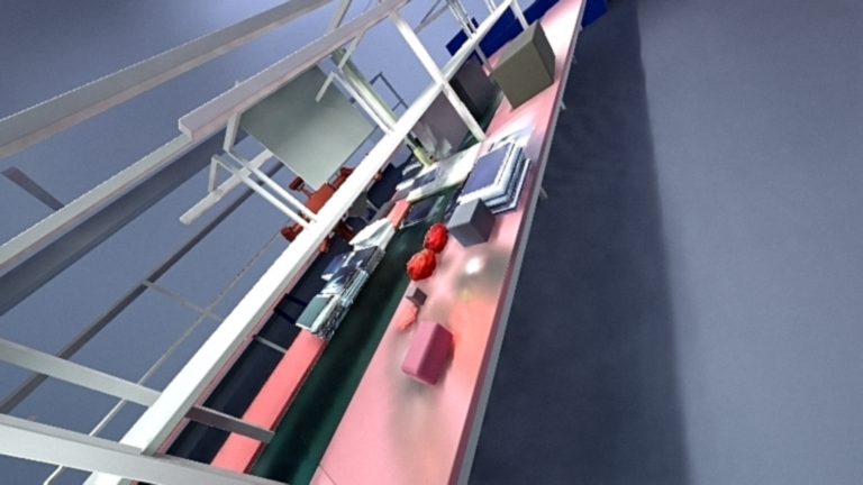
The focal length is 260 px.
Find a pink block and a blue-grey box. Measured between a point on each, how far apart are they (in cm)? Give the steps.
Pink block: at (424, 365), depth ≈ 69.7 cm
Blue-grey box: at (470, 228), depth ≈ 96.1 cm
Gap across the image ≈ 41.3 cm
Depth gap = 96.1 − 69.7 = 26.4 cm
Straight-line distance = √(gap across the image² + depth gap²) = √(41.3² + 26.4²) = 49.0 cm
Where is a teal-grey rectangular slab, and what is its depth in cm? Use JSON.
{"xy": [312, 311], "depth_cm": 141.2}
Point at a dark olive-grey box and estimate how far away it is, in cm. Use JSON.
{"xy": [519, 74], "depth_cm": 159.1}
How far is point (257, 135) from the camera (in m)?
1.344
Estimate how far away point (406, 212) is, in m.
1.870
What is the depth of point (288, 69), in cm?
77.5
